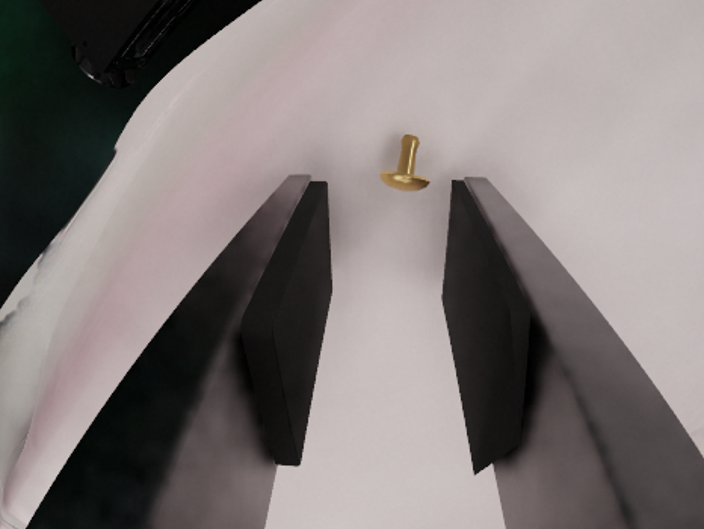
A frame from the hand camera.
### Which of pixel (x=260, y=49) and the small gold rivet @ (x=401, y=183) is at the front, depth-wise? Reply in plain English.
Pretty sure it's the small gold rivet @ (x=401, y=183).

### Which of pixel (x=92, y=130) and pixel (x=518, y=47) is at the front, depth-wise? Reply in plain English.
Pretty sure it's pixel (x=518, y=47).

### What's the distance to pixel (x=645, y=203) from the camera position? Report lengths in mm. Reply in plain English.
That's 73 millimetres.

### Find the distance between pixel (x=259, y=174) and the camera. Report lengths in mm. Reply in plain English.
Roughly 78 millimetres.

